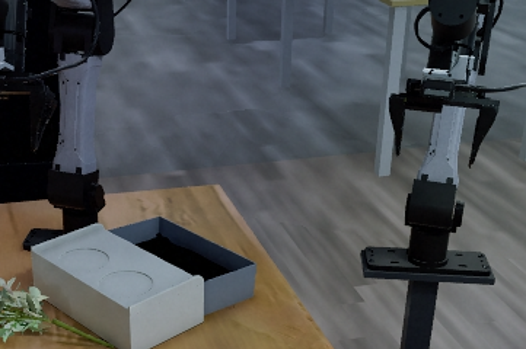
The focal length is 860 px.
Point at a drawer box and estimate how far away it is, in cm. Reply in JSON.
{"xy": [139, 303], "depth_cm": 117.8}
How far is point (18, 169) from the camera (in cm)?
220.4
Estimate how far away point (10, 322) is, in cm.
125.2
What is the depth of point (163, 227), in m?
1.49
